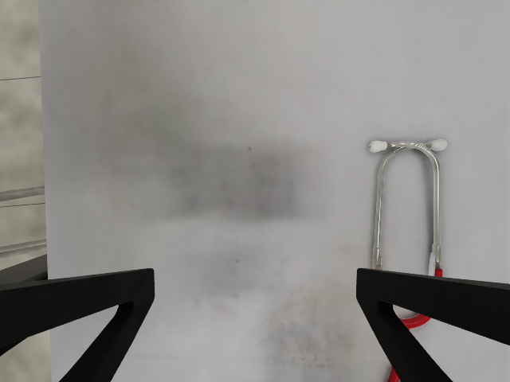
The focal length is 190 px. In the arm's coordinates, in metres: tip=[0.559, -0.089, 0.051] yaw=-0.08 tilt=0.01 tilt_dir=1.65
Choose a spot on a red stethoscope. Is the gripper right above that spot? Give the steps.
Red stethoscope: at (437, 176)
Spot straight below the gripper: (255, 224)
Error right in the picture ≈ 0.172 m
Error up in the picture ≈ 0.049 m
Picture right, in the arm's axes = (cos(yaw), sin(yaw)) = (cos(-0.08), sin(-0.08)) = (0.997, -0.080)
Picture up, in the arm's axes = (-sin(yaw), cos(yaw)) = (0.080, 0.997)
Move = error right × picture right + error up × picture up = 0.172 × (0.997, -0.080) + 0.049 × (0.080, 0.997) = (0.175, 0.035) m
Target = tip + move = (0.559, -0.089) + (0.175, 0.035) = (0.734, -0.054) m
Length of the move = √(0.175² + 0.035²) = 0.178 m
Lined up (within 0.02 m)? 0.178 ≥ 0.02, so no
